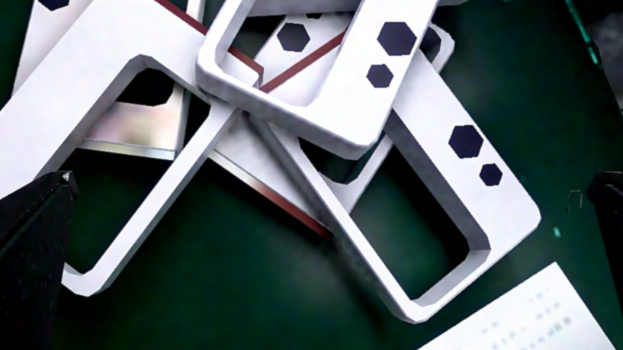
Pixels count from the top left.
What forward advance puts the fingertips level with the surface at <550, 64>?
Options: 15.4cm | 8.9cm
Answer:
15.4cm
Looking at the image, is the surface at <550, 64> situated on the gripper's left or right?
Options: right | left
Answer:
right
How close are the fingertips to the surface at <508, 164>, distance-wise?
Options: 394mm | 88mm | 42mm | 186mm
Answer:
186mm
